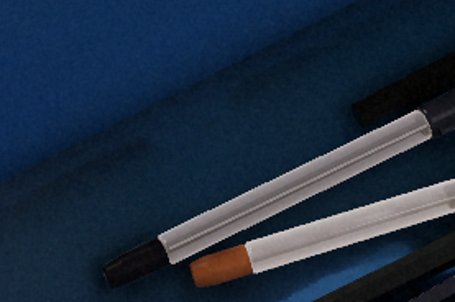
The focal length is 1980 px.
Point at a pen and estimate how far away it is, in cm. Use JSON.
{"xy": [395, 138], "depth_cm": 51.8}
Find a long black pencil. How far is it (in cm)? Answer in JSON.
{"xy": [380, 289], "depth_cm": 49.0}
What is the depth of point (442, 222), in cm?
51.1
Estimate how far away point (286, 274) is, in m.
0.505
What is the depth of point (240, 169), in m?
0.525
